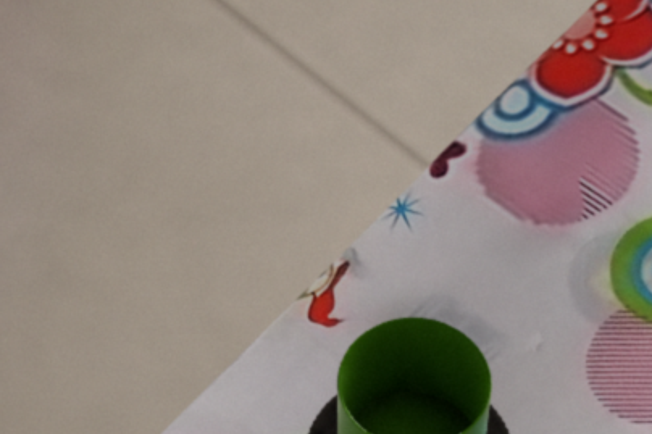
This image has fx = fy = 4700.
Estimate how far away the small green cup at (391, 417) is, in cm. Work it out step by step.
True span ~ 5.1 cm
Opposite edges: (337, 417), (489, 417)
Span in the image = 489 - 337 = 152 px
Depth = focal length * true span / span in the image = 4700 * 5.1 / 152 = 157.7 cm
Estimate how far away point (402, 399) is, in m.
1.635
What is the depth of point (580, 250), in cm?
184.3
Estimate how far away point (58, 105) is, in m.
2.741
